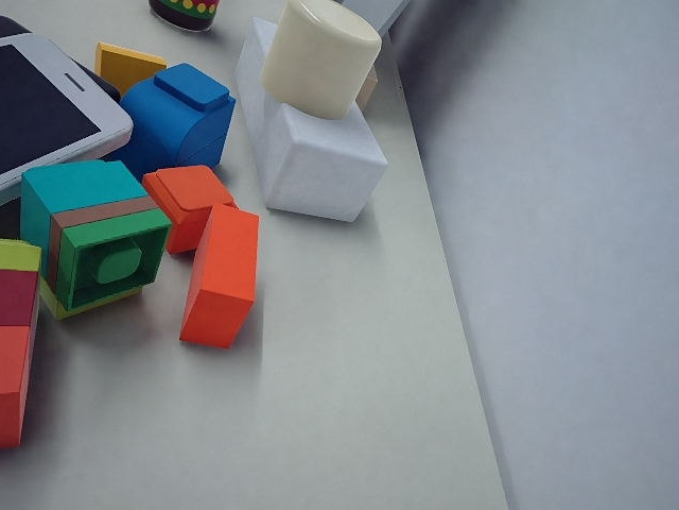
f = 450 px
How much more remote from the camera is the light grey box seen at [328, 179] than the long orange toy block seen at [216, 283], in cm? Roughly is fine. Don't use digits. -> nine centimetres
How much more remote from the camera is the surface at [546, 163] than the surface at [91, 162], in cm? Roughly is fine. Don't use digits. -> eleven centimetres
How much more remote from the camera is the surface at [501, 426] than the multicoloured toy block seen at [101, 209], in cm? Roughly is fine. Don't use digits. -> nine centimetres
